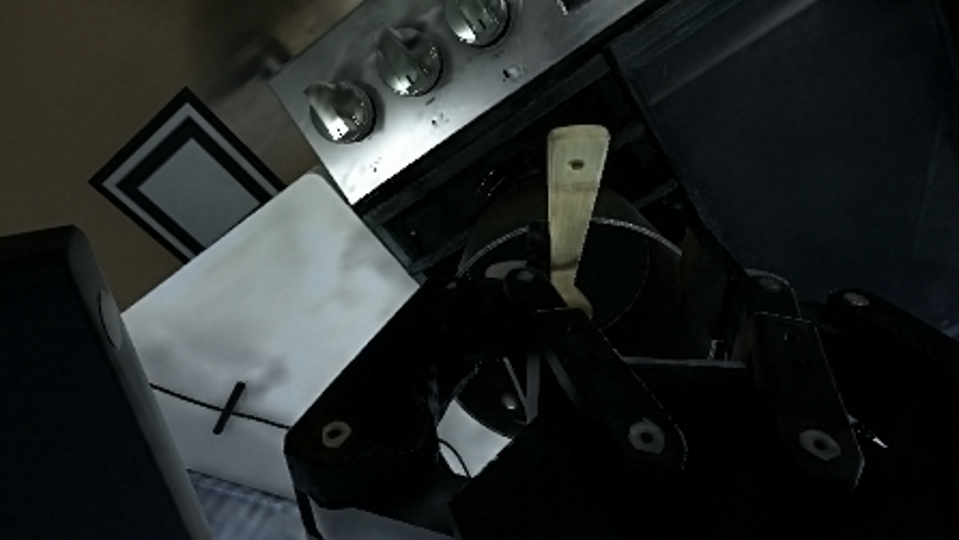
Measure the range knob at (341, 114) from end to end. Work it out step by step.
Physical size ≈ 5.3 cm
Edges: (333, 81), (349, 143)
Size in pixels = sqrt((349 - 333)^2 + (143 - 81)^2) = 64 px
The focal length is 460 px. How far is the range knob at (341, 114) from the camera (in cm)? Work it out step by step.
Distance from the camera = focal length * physical size / size in pixels = 460 * 5.3 / 64 = 38.1 cm
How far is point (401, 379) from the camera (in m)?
0.09
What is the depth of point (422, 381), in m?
0.10
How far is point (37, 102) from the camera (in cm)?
127.2
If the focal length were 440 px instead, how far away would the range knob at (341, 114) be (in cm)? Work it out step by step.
Distance from the camera = focal length * physical size / size in pixels = 440 * 5.3 / 64 = 36.4 cm
